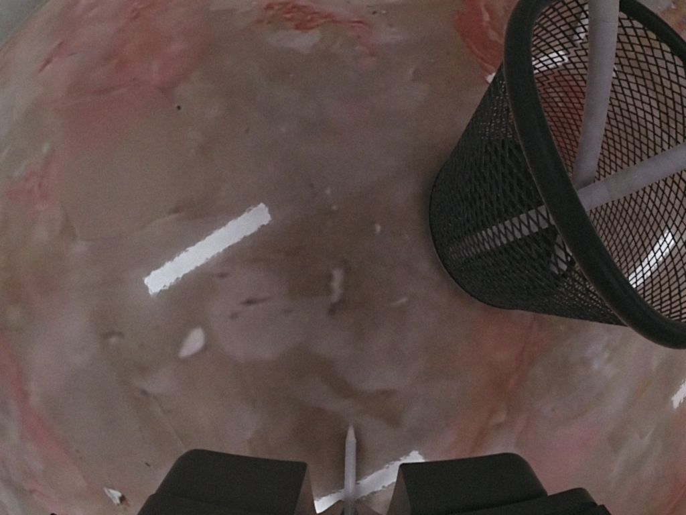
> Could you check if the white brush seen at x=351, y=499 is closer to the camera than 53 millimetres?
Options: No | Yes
No
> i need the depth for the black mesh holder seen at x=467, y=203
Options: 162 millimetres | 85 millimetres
85 millimetres
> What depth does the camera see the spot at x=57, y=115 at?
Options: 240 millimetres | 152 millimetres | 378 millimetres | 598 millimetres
152 millimetres
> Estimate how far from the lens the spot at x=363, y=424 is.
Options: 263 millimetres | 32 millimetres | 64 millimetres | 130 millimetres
130 millimetres
